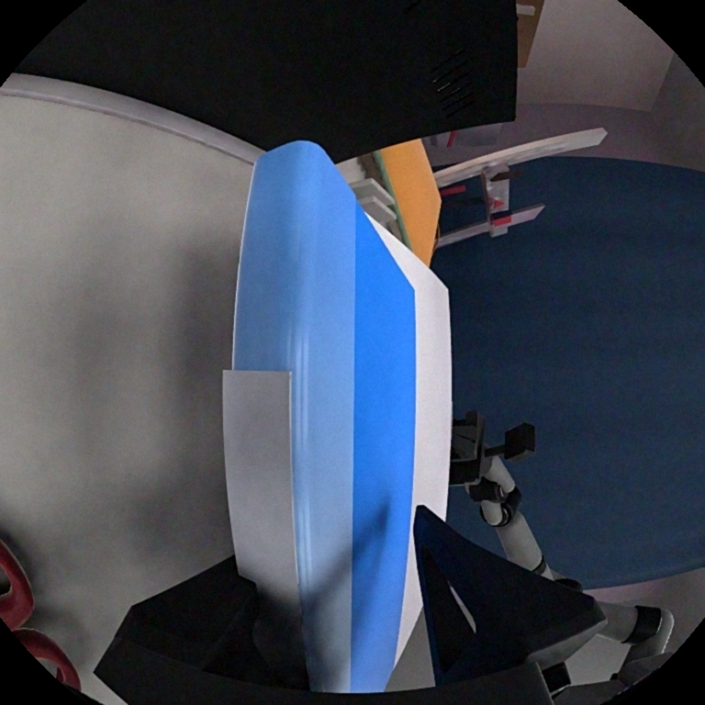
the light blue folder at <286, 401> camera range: 4.7 centimetres
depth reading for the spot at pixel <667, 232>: 78.1 centimetres
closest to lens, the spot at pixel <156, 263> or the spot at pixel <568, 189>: the spot at pixel <156, 263>
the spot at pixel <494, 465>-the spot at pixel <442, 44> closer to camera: the spot at pixel <442, 44>
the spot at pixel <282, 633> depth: 4.5 centimetres
